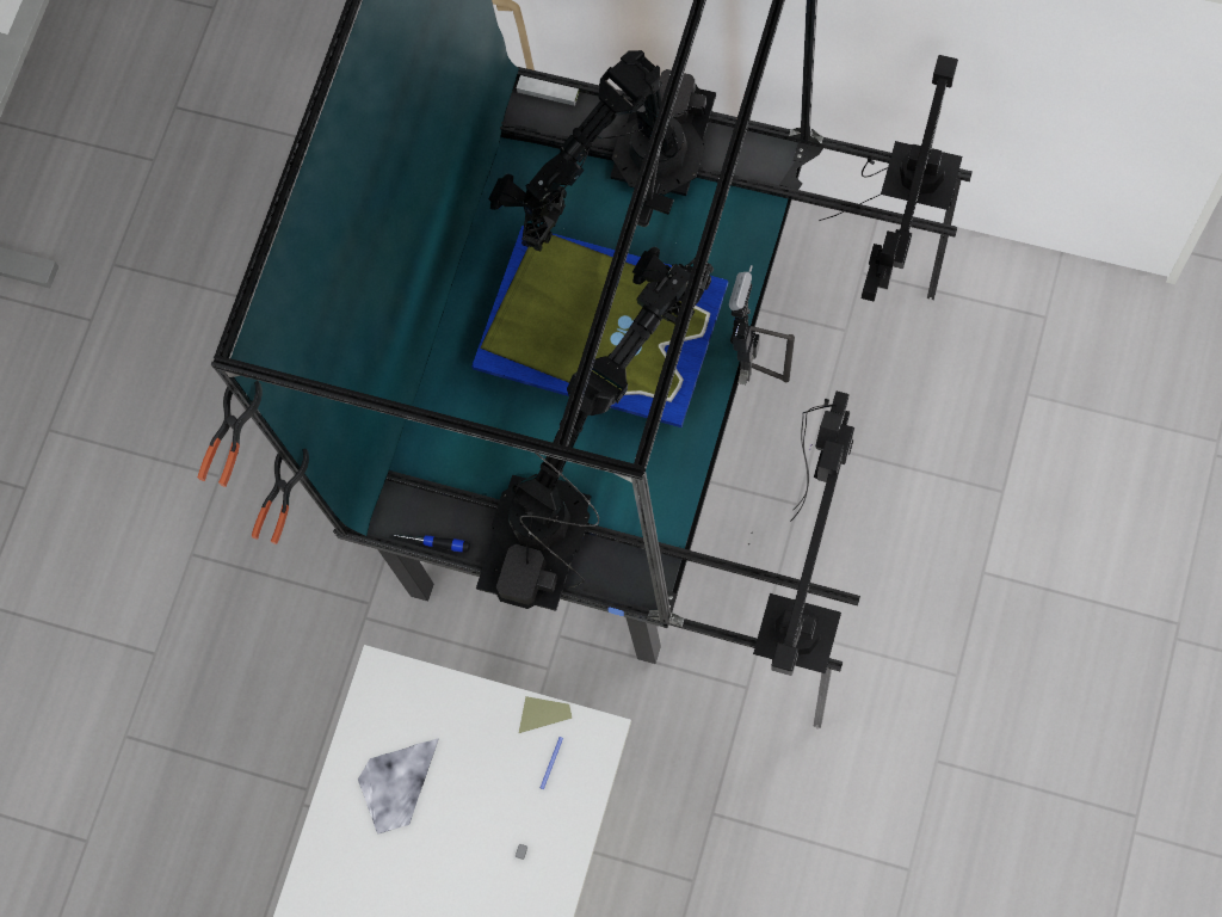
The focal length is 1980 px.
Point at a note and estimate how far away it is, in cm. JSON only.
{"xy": [531, 714], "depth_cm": 428.9}
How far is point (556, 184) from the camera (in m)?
4.27
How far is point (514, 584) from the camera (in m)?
4.28
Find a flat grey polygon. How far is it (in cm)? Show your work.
Location: (395, 770)
Endpoints: (395, 751), (414, 810)
Size in pixels = sqrt((414 - 395)^2 + (810 - 751)^2) = 62 px
True size ≈ 13.5 cm
Distance = focal length * true size / size in pixels = 1980 * 13.5 / 62 = 431.1 cm
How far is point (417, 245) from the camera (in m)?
4.36
